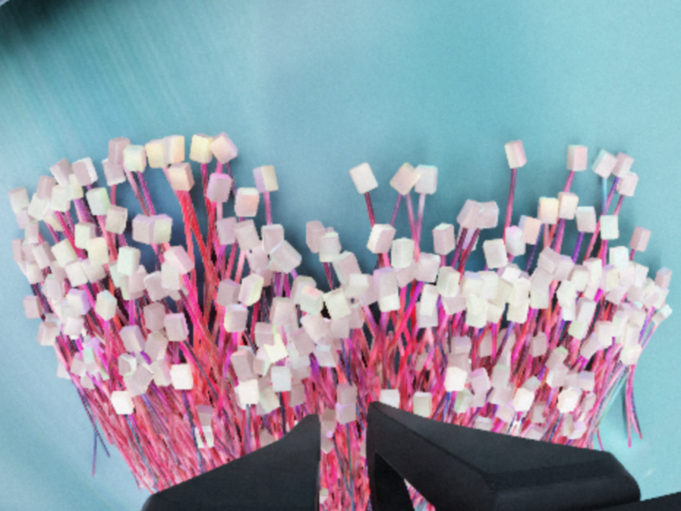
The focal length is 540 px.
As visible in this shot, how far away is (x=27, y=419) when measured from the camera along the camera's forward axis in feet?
0.501

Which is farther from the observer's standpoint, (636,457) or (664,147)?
(636,457)

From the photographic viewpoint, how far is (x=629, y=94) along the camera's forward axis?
117mm

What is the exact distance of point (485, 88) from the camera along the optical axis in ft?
0.376

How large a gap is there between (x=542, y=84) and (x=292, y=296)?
76mm

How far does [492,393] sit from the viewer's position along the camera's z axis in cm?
13.2

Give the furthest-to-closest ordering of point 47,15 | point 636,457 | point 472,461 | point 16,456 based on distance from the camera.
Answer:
1. point 636,457
2. point 16,456
3. point 47,15
4. point 472,461

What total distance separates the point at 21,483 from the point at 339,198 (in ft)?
0.542

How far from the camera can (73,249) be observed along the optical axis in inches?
4.73

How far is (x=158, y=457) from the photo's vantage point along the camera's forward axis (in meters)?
0.144

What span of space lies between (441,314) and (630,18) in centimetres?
8.6

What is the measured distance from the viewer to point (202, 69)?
10.8cm

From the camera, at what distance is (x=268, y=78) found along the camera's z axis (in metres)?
0.111

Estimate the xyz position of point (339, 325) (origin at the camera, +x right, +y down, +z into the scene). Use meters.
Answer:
(0.000, 0.015, 0.118)

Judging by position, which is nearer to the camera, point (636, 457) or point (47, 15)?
point (47, 15)

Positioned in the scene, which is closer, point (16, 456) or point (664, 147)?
point (664, 147)

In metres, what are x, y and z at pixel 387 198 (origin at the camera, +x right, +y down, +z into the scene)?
(0.011, -0.013, 0.126)

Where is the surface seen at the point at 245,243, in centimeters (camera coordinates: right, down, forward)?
(-2.0, -0.3, 11.3)

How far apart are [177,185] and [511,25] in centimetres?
8.2

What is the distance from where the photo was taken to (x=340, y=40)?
0.108 m

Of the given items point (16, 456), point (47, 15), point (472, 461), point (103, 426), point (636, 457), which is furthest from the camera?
point (636, 457)

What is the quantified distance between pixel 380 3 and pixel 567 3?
0.143ft
